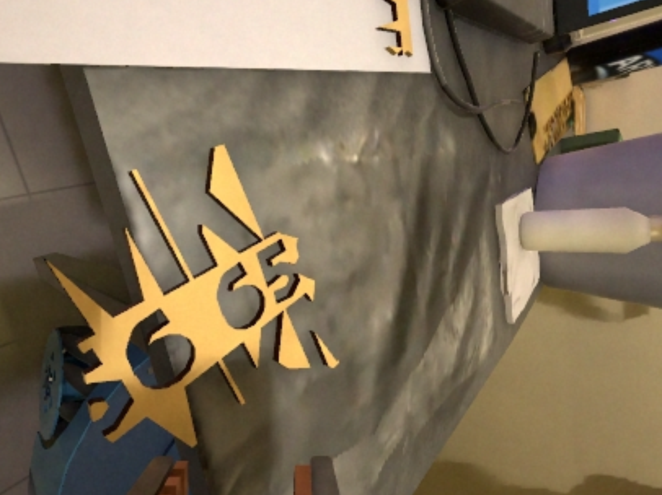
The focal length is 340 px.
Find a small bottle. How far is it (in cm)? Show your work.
Position in the image: (630, 236)
Opposite edges: (584, 210), (584, 252)
Size in pixels = 252 - 210 = 42 px
Real size ~ 3.4 cm
Distance from the camera = focal length * real size / size in pixels = 340 * 3.4 / 42 = 27.5 cm
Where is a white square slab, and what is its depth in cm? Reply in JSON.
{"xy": [514, 267], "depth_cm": 29.4}
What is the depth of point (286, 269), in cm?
12.1
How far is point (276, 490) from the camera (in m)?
0.118
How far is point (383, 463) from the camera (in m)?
0.165
